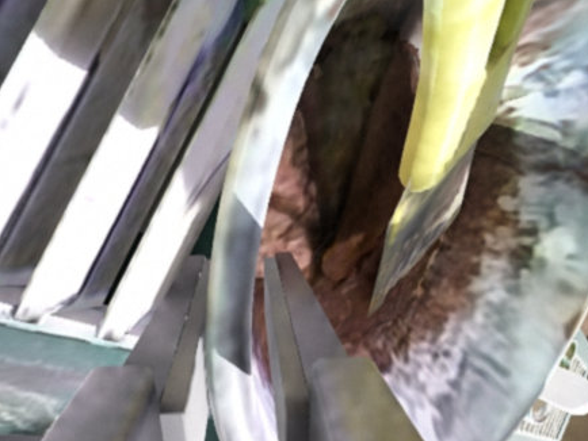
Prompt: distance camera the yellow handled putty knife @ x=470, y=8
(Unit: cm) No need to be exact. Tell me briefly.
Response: 7 cm.

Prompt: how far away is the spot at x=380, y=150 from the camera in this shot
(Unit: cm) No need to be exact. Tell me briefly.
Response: Looks like 15 cm.

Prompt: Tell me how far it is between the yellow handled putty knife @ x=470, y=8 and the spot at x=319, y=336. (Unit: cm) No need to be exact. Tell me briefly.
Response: Straight line: 6 cm.

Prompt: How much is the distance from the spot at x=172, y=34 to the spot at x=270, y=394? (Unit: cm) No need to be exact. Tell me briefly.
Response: roughly 16 cm

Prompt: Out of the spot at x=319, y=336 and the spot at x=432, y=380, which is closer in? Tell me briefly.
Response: Looks like the spot at x=319, y=336.

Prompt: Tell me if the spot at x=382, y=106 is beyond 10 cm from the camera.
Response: yes

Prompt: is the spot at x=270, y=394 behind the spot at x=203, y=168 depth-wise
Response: no

